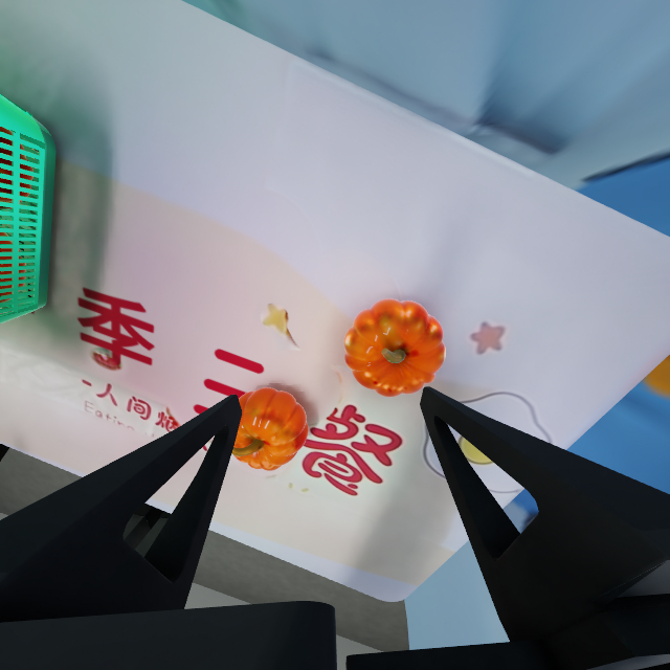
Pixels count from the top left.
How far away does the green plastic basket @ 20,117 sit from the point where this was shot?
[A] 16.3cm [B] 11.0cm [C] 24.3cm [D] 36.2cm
[A]

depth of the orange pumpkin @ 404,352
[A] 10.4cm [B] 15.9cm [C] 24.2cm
[B]

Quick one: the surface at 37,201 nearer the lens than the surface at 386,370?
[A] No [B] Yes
[A]

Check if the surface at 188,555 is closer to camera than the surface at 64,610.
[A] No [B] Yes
[A]

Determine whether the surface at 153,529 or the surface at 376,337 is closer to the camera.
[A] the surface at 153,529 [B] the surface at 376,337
[B]

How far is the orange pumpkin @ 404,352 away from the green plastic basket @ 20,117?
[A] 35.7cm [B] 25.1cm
[A]

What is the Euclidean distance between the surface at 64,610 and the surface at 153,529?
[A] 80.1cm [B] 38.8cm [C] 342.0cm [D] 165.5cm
[A]

